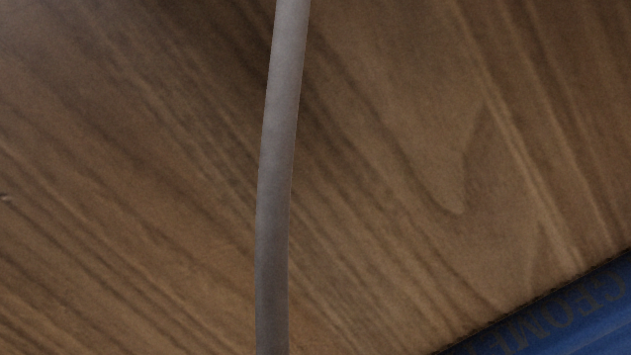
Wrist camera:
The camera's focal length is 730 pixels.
Query: Let me know how far beyond point [269, 79] point [362, 194] sits along the viewing direction. Answer in millimeters.
Result: 146mm
Query: distance from camera to point [343, 26] (millimeters)?
Result: 192mm
Query: What's the depth to point [232, 259] (millimeters)?
Result: 225mm
Query: Estimate how far from the lens point [14, 255] is. Answer in millimeters.
Result: 203mm
Query: What's the straight distance from point [232, 259] over to point [269, 79] (millimeters)?
Result: 153mm
Query: How much distance separates the camera from point [39, 279] (millimeters)?
Result: 210mm
Query: What is the true 3D distance from point [39, 279] to point [14, 255] (millimeters)?
Result: 11mm
Query: What distance separates point [343, 26] from point [362, 194] (millimeters)?
Result: 56mm
